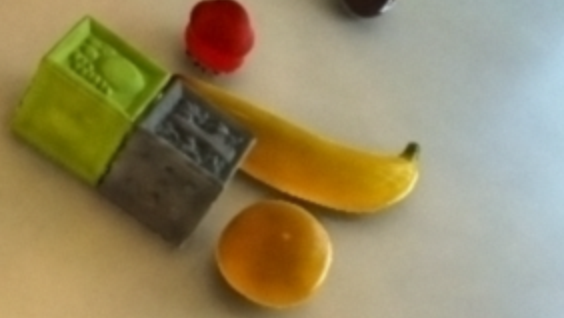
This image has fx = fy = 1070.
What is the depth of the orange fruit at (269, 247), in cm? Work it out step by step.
Real span ≈ 5.8 cm
Opposite edges: (236, 214), (313, 291)
Span in the image = √((313 - 236)² + (291 - 214)²) = 109 px
Depth = focal length · real span / span in the image = 1070 · 5.8 / 109 = 56.9 cm
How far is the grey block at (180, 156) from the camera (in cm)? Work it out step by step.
Real span ≈ 7.5 cm
Opposite edges: (136, 219), (216, 106)
Span in the image = √((216 - 136)² + (219 - 106)²) = 138 px
Depth = focal length · real span / span in the image = 1070 · 7.5 / 138 = 58.2 cm
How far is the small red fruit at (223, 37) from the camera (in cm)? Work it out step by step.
Real span ≈ 4.4 cm
Opposite edges: (184, 37), (254, 37)
Span in the image = 254 - 184 = 70 px
Depth = focal length · real span / span in the image = 1070 · 4.4 / 70 = 67.3 cm
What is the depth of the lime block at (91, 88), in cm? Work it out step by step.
Real span ≈ 7.5 cm
Opposite edges: (46, 155), (125, 41)
Span in the image = √((125 - 46)² + (155 - 41)²) = 139 px
Depth = focal length · real span / span in the image = 1070 · 7.5 / 139 = 57.7 cm
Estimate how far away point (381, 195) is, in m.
0.67
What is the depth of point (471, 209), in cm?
76.2
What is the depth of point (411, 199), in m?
0.73
